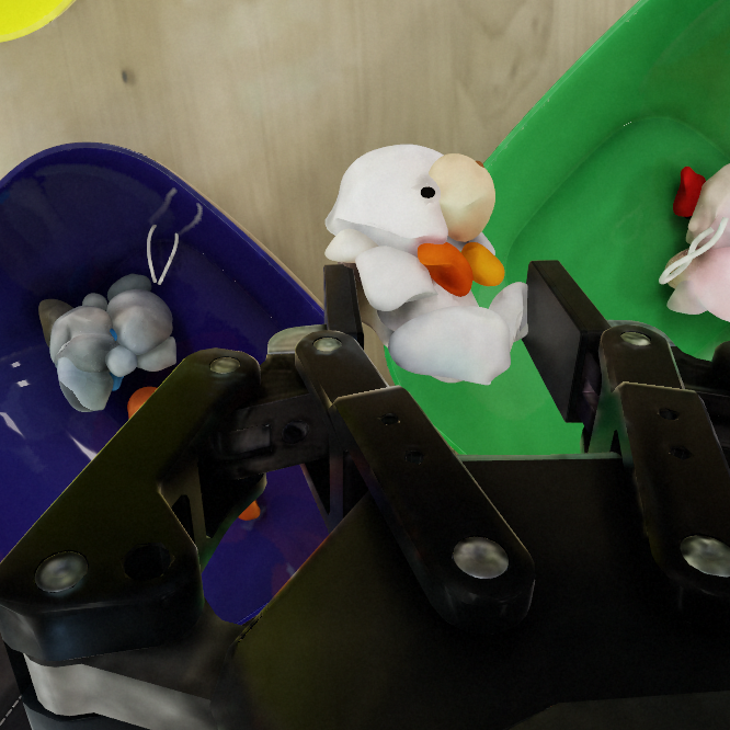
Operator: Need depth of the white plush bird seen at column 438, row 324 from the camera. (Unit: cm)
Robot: 15 centimeters
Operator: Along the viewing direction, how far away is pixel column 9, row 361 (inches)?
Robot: 13 inches
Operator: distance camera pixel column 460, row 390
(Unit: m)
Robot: 0.30 meters
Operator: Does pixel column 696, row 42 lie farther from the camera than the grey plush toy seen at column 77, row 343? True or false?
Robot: false
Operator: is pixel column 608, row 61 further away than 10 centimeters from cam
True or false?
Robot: true
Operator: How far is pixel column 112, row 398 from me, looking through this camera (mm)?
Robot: 360 millimeters
